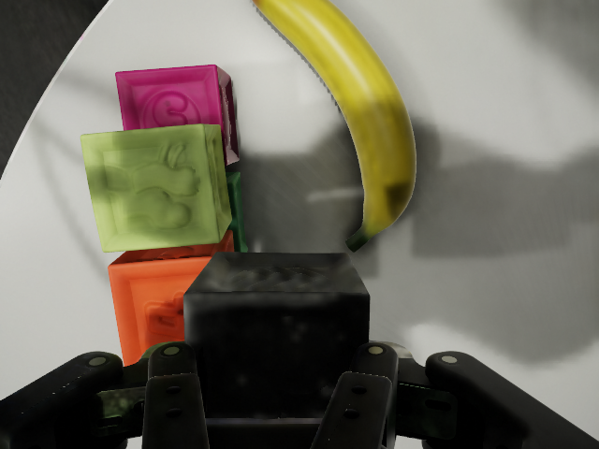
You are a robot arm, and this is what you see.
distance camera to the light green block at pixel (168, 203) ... 21.5 centimetres
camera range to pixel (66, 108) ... 30.9 centimetres
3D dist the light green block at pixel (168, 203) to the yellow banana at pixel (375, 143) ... 12.9 centimetres
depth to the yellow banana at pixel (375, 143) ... 28.1 centimetres
